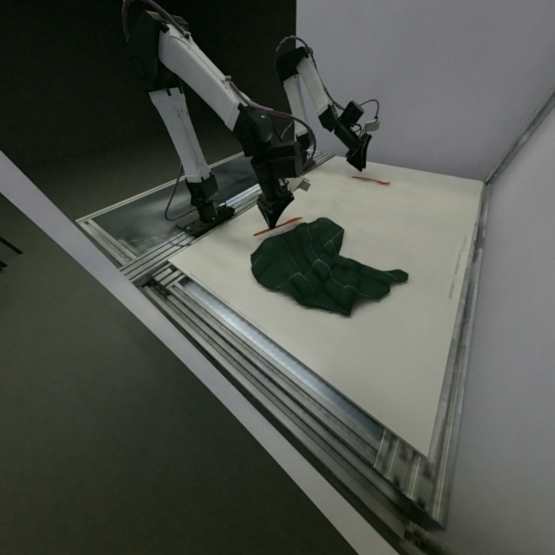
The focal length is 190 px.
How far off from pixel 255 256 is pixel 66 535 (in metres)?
1.28

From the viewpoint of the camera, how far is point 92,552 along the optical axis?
2.243 feet

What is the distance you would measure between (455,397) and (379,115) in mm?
1181

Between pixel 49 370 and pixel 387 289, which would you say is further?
pixel 49 370

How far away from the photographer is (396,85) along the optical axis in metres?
0.82

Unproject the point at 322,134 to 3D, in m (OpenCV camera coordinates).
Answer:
(0.269, -0.858, 1.126)

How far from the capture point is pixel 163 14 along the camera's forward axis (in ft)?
1.12

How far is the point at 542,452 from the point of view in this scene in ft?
0.61

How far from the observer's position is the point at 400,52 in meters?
0.76

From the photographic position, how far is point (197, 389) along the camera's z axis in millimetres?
1013

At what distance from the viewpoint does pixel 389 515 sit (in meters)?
0.26

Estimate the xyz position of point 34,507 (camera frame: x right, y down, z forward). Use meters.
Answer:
(-0.987, 0.934, 0.763)

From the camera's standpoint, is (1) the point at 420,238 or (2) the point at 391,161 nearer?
(1) the point at 420,238

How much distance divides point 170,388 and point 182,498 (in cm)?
44.0

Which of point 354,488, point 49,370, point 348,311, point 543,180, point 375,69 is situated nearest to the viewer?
point 354,488

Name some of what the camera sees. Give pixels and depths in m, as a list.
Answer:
- dark green napkin (315, 247): 0.578 m

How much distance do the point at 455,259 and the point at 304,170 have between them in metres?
0.79

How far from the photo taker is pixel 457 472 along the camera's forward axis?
262mm
